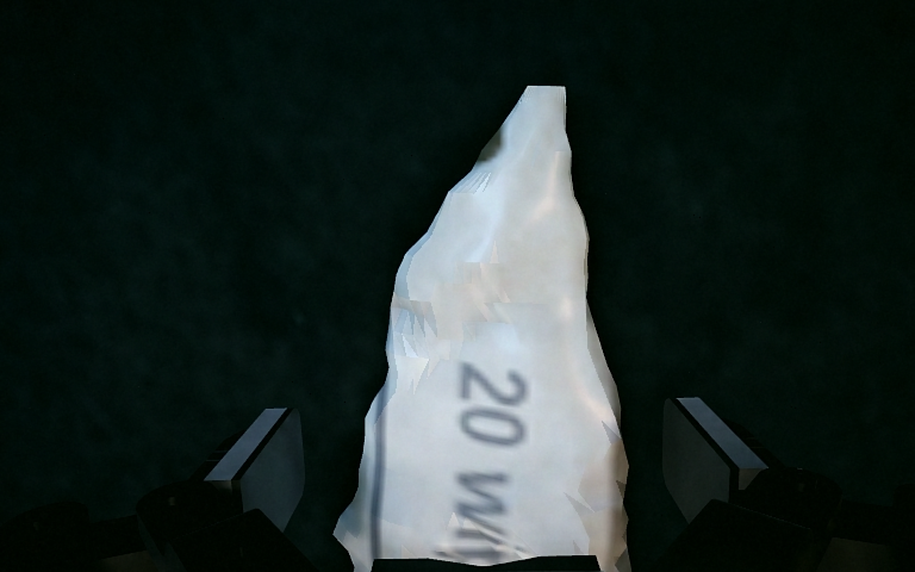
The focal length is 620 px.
camera-to-pixel column 311, row 457 distance:
17.1 cm
sideways alignment to pixel column 25, row 20:
left 11.3 cm
jaw tip to pixel column 64, row 445 distance:
11.9 cm
pixel column 311, row 457 lateral offset from the jaws:
left 4.7 cm
forward fingertip travel left to pixel column 25, row 20:
1.6 cm
